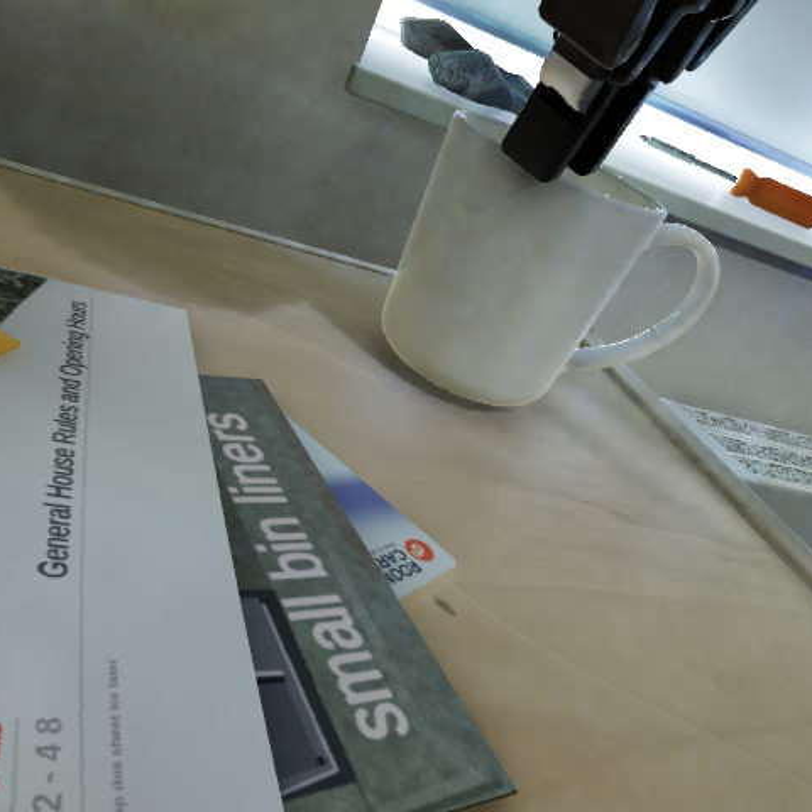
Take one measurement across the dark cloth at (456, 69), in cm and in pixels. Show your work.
True size ~ 3.4 cm
Edges: (444, 87), (473, 47)
Apparent size = sqrt((473 - 444)**2 + (87 - 47)**2) = 49 px
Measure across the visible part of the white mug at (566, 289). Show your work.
True size ~ 12.5 cm
Edges: (411, 233), (683, 332)
Apparent size = sqrt((683 - 411)**2 + (332 - 233)**2) = 289 px
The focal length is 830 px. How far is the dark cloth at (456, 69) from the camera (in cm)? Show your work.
Depth = focal length * true size / apparent size = 830 * 3.4 / 49 = 57.6 cm
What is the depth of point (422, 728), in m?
0.182
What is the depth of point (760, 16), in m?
0.970
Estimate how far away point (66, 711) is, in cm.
14.9
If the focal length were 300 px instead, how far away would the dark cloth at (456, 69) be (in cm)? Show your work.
Depth = focal length * true size / apparent size = 300 * 3.4 / 49 = 20.8 cm
